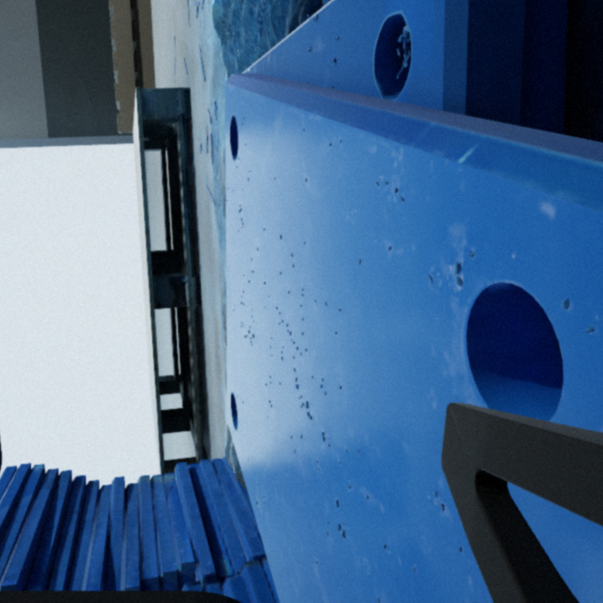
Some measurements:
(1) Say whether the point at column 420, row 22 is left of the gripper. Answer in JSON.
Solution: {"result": false}
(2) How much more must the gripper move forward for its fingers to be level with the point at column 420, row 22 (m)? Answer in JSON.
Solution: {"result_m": 0.158}
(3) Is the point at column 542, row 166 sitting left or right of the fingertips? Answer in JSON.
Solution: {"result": "right"}
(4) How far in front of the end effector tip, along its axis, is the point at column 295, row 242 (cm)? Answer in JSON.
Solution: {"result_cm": 23.2}
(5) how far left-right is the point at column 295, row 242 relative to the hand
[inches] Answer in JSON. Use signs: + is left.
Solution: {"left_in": -1.8}
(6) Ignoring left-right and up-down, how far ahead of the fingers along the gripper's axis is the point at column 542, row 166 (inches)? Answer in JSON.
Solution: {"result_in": 1.6}
